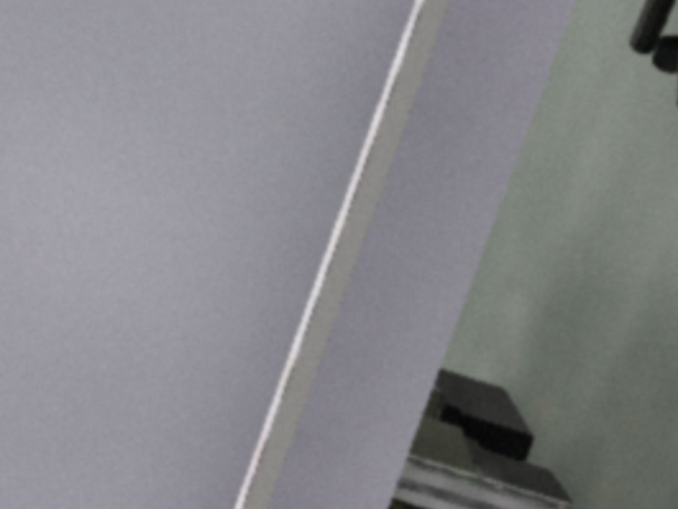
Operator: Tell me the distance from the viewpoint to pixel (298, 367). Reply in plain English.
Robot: I'd estimate 1106 mm.
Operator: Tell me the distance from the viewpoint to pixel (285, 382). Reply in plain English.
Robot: I'd estimate 1111 mm.
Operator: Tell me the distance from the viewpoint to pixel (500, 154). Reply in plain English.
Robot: I'd estimate 1104 mm.
